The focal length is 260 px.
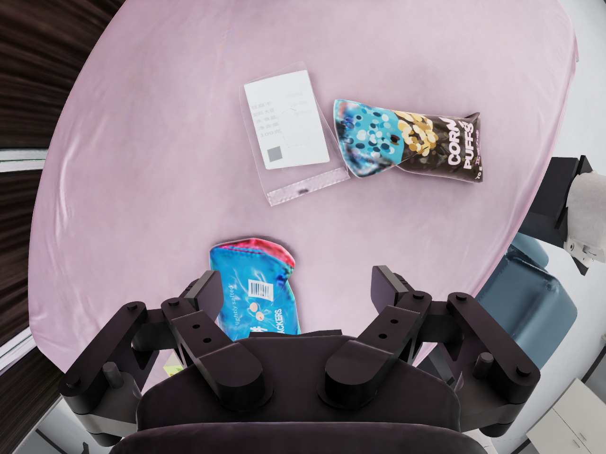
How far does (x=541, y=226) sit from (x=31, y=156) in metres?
1.068

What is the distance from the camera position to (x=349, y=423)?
0.077ft

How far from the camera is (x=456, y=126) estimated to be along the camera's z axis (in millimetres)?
252

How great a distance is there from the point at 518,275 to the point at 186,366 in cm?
59.1

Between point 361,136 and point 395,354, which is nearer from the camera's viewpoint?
point 395,354

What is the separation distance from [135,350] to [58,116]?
1.913 feet

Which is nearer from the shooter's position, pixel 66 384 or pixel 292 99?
pixel 66 384

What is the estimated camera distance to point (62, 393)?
0.038m

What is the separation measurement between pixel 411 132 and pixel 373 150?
0.047 metres

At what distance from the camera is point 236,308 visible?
0.973 feet

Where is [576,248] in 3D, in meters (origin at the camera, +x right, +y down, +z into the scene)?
(0.534, 0.042, 0.310)

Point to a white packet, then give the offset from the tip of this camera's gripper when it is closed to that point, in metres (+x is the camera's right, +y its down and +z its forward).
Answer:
(280, 147), offset (-0.020, -0.115, 0.119)

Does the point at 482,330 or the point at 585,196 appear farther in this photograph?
the point at 585,196

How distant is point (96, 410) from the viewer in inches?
1.72

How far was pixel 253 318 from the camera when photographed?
0.967 ft

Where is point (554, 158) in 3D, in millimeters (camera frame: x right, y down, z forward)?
(520, -141, 350)

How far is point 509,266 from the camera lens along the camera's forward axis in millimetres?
443

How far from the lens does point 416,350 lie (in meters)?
0.091
